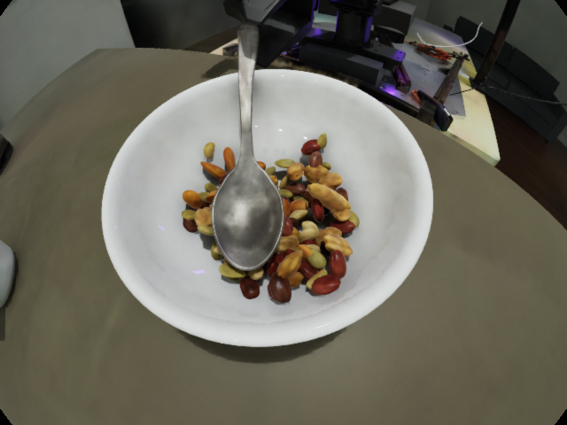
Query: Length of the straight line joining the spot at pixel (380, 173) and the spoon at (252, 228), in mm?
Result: Around 83 mm, point to point.
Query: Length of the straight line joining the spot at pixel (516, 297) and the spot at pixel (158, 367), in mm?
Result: Around 282 mm, point to point.
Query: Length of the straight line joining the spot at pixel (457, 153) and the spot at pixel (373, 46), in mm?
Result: Around 262 mm, point to point.
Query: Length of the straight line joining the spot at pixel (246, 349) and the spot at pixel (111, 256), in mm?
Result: Around 92 mm, point to point.
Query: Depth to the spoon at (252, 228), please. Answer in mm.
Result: It's roughly 133 mm from the lens.
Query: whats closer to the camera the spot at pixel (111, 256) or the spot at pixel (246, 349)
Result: The spot at pixel (111, 256).
